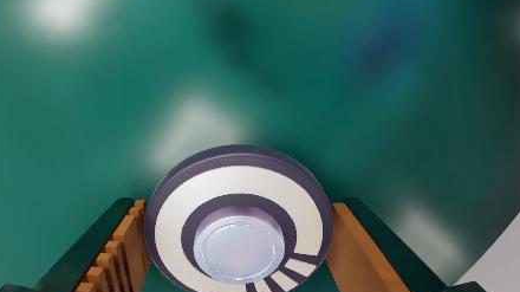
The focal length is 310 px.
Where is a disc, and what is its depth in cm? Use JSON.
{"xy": [213, 245], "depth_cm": 6.2}
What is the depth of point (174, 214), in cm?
6.3
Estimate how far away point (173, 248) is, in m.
0.067
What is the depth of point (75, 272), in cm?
4.2
